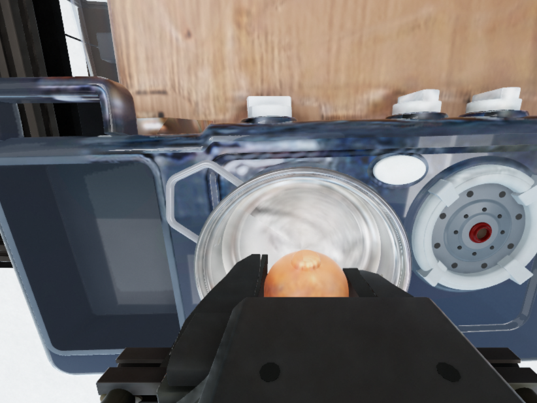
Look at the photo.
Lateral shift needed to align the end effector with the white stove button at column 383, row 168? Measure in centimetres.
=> right by 4.7 cm
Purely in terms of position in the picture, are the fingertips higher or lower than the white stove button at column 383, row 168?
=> lower
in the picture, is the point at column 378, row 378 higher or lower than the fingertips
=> lower
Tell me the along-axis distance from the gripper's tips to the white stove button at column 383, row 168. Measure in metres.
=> 0.050 m
